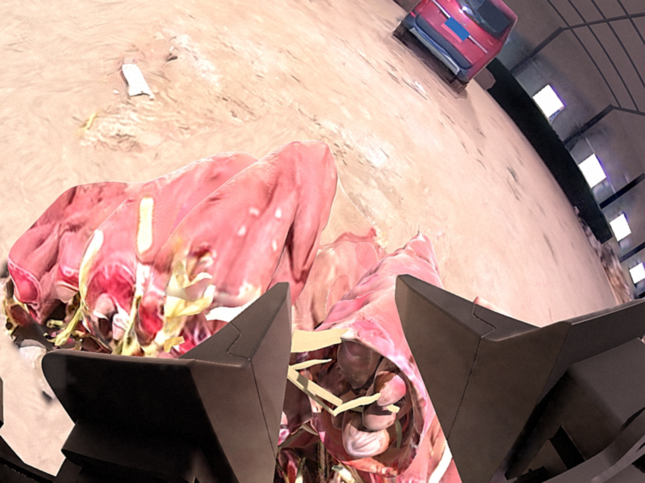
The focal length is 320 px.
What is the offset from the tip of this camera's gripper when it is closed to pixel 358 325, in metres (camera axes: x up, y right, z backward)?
(-0.037, 0.016, -0.094)

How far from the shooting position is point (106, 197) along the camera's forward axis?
42.5 centimetres

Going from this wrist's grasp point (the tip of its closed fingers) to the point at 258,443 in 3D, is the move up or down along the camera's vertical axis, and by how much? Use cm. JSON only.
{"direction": "down", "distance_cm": 2.4}

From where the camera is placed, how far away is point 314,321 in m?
0.38

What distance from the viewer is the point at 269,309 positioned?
0.08m

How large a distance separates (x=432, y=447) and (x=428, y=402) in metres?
0.10

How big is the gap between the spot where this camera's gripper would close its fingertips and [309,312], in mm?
288

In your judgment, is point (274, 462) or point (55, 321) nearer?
point (274, 462)

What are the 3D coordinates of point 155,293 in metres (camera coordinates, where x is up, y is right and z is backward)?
(-0.042, -0.136, -0.238)

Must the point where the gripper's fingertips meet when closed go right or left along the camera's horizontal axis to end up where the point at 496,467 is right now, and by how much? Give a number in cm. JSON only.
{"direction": "right", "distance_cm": 2.9}

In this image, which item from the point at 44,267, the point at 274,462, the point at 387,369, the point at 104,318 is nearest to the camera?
the point at 274,462

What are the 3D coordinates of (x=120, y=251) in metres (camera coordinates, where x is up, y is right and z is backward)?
(-0.011, -0.213, -0.295)

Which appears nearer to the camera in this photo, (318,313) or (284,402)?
(284,402)

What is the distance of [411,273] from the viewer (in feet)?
0.96

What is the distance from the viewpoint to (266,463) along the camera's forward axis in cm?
6.2

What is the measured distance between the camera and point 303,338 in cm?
17.6

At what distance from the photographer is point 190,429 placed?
0.125 feet

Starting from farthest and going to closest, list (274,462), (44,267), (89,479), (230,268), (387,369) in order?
(44,267), (230,268), (387,369), (274,462), (89,479)

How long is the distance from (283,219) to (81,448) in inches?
10.62

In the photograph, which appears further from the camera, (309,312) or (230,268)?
(309,312)

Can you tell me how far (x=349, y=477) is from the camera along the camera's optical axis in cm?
29.9

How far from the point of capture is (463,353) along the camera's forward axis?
0.214ft

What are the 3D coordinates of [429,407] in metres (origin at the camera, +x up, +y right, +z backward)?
(-0.121, 0.078, -0.205)

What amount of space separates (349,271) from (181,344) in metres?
0.25

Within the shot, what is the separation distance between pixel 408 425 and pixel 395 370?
8.5cm

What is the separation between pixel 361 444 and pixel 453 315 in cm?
18.1

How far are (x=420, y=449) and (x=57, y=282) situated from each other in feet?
1.54
